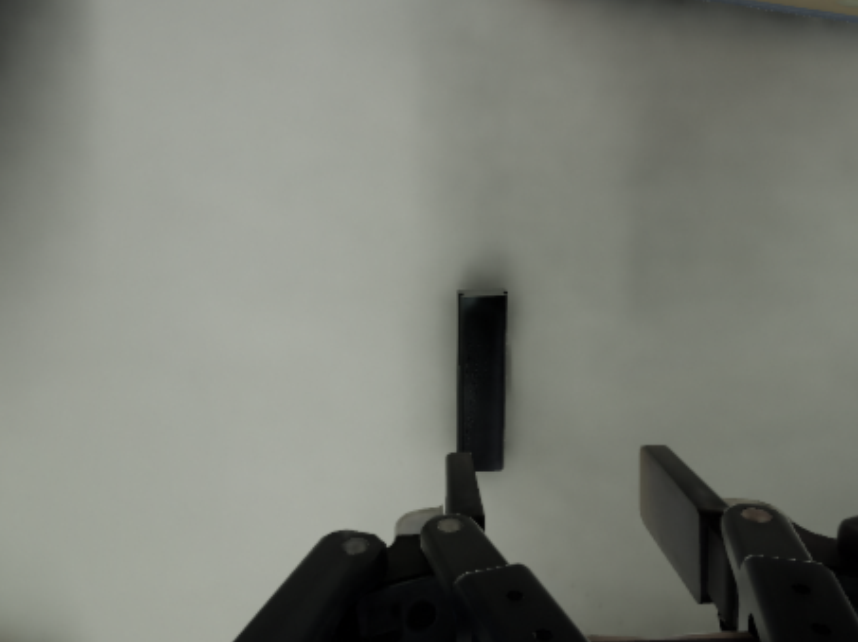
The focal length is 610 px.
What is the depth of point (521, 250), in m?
0.234
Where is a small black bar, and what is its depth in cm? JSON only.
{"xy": [485, 341], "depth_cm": 22.1}
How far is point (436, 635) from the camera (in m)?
0.115
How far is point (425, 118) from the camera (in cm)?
22.6
